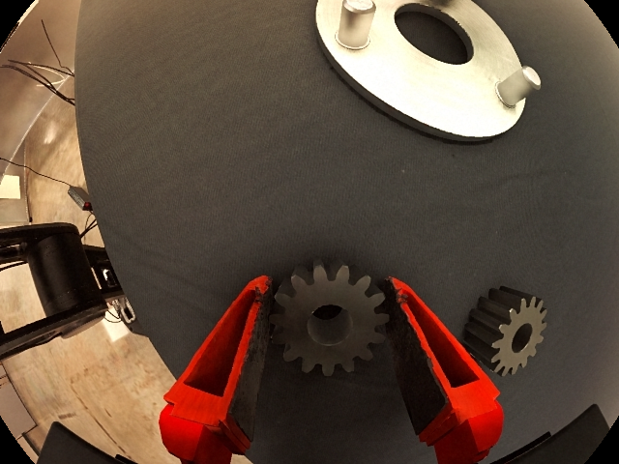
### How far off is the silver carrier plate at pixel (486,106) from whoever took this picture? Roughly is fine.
around 0.10 metres

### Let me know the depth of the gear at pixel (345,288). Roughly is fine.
around 0.08 metres

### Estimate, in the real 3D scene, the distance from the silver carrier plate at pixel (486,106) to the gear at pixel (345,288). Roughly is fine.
around 0.12 metres

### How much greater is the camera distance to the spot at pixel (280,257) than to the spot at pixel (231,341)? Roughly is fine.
around 0.03 metres

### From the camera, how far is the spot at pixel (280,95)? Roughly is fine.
around 0.10 metres

